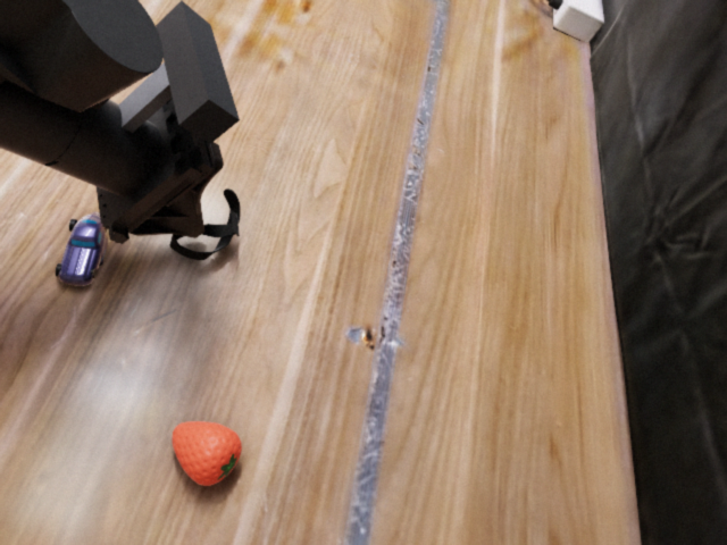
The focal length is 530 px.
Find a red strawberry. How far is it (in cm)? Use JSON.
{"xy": [199, 442], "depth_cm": 36.4}
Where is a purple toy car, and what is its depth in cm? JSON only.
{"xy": [77, 256], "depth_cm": 43.0}
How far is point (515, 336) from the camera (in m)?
0.541
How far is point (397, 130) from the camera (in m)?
0.647
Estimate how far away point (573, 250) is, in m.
0.634
